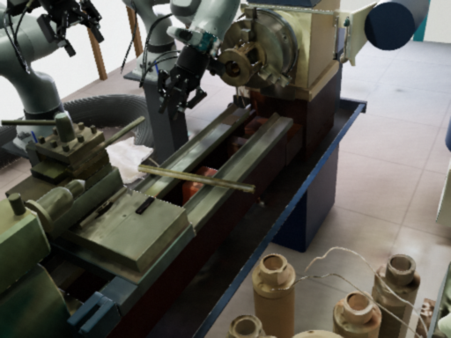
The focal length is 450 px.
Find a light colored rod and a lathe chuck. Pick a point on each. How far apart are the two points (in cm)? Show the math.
Light colored rod: at (193, 179), depth ≈ 130.8 cm
Lathe chuck: at (258, 47), depth ≈ 143.4 cm
Gap in the image plane ≈ 46.5 cm
Depth gap = 143.4 − 130.8 = 12.6 cm
Distance = √(gap in the image plane² + depth gap²) = √(46.5² + 12.6²) = 48.2 cm
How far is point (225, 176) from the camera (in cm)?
135.5
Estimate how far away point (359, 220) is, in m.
2.295
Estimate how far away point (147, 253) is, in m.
1.004
